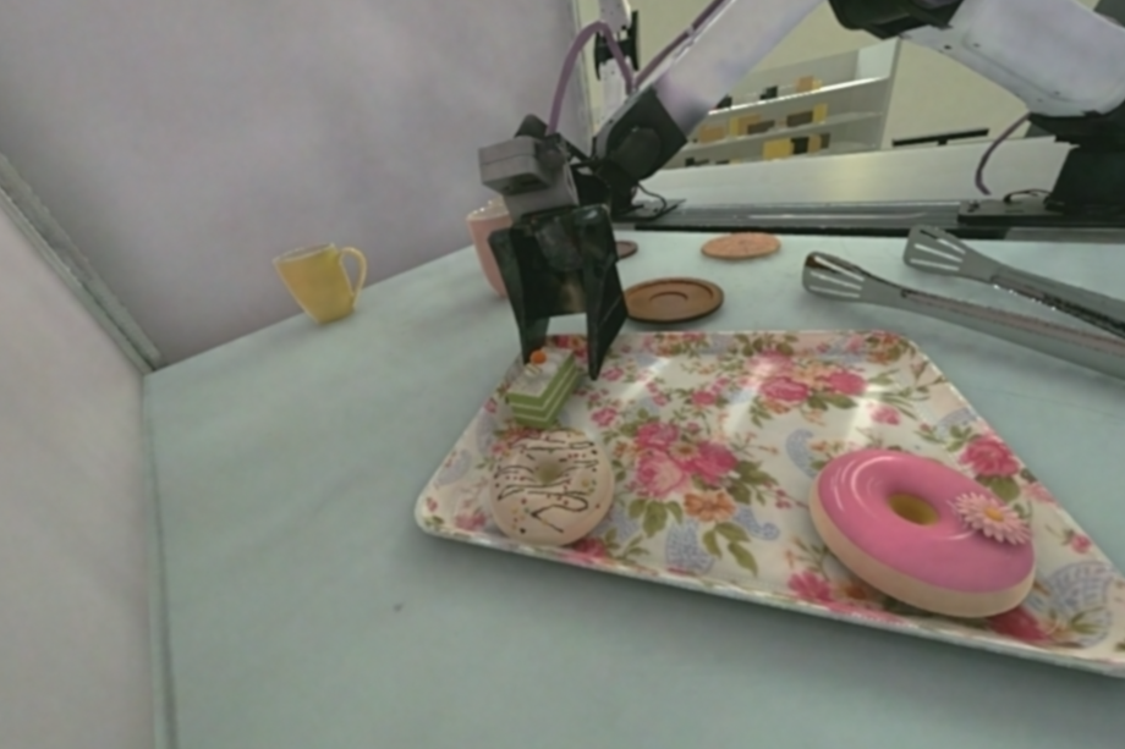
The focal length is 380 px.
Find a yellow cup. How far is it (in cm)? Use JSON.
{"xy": [314, 276], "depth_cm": 54.2}
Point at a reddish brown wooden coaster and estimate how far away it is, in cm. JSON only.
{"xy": [673, 299], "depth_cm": 43.0}
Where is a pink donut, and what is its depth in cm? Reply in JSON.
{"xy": [878, 501], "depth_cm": 16.4}
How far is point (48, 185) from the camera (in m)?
0.469
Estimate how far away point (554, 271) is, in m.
0.331
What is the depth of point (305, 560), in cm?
22.6
